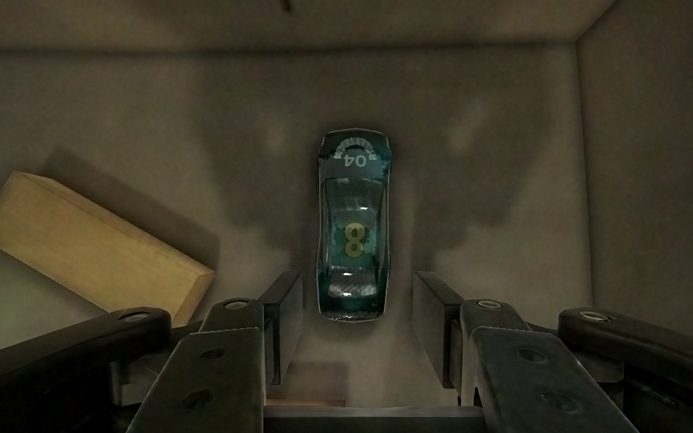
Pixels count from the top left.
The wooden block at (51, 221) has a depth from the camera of 10.9 cm.
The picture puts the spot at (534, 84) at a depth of 12.7 cm.
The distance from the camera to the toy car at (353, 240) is 10.2 cm.
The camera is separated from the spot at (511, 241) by 12.1 cm.
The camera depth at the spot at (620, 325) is 5.6 cm.
